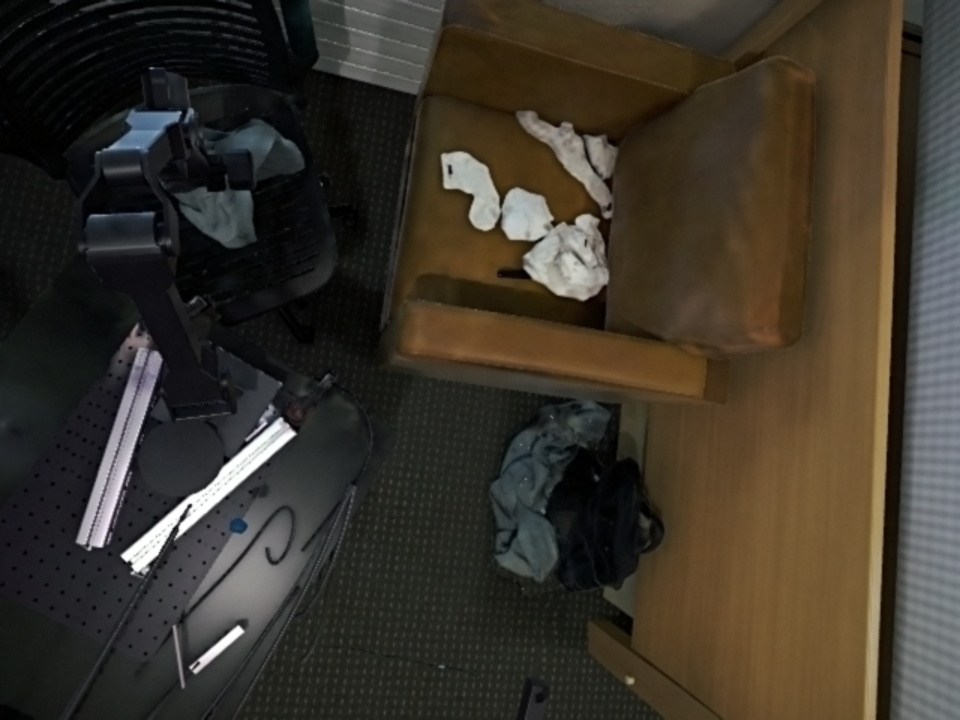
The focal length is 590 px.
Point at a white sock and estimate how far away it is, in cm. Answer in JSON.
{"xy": [528, 210], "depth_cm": 138.2}
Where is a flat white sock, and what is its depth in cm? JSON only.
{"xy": [471, 170], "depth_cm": 138.4}
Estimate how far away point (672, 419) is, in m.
1.589
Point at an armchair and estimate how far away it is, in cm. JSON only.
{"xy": [743, 254], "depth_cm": 112.7}
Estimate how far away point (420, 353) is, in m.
1.113
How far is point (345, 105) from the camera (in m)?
1.797
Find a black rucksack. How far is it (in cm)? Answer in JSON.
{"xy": [597, 501], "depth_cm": 165.2}
